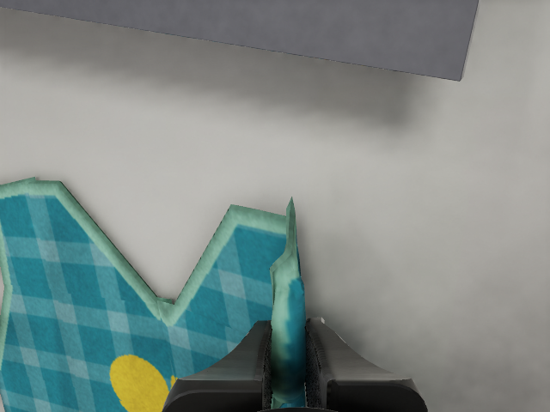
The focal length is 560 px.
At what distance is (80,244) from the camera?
0.322 meters

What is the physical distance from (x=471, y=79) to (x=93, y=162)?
7.78 inches

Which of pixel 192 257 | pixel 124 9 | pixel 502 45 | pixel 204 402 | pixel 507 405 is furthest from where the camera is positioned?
pixel 192 257

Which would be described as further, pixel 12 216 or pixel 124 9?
pixel 12 216

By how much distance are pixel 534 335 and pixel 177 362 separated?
188mm

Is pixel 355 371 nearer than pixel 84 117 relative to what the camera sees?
Yes

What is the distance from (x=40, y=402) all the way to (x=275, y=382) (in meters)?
0.264

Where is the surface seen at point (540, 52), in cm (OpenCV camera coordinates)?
(9.7, -5.6, 20.5)

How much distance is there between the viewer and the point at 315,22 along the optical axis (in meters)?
0.155

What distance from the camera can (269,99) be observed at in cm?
25.3

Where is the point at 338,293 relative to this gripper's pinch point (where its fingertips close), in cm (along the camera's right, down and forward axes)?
(2.6, -0.9, 6.5)

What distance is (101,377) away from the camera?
35.3 cm

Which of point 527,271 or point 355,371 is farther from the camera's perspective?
point 527,271

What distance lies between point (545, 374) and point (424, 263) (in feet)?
0.231

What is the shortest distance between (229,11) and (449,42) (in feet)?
0.207

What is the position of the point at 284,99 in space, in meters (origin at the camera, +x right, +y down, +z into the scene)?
(0.004, -0.047, 0.250)

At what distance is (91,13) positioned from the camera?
18.3 centimetres

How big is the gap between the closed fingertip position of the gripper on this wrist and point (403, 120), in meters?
0.103

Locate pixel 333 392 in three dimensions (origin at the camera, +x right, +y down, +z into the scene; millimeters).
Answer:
(14, 45, 134)

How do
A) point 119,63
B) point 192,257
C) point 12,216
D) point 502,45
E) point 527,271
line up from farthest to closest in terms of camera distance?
point 12,216, point 192,257, point 119,63, point 527,271, point 502,45

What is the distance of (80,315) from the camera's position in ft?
1.122

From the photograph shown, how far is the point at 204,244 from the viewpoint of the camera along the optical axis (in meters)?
0.294

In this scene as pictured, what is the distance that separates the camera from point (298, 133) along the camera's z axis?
0.253 m

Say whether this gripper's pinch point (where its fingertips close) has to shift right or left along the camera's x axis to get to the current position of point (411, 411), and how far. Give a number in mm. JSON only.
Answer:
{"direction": "right", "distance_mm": 28}

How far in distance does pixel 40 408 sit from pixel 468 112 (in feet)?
1.120

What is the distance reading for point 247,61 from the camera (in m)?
0.251

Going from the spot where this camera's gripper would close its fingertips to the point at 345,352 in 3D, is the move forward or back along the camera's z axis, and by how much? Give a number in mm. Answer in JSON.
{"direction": "back", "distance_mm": 40}
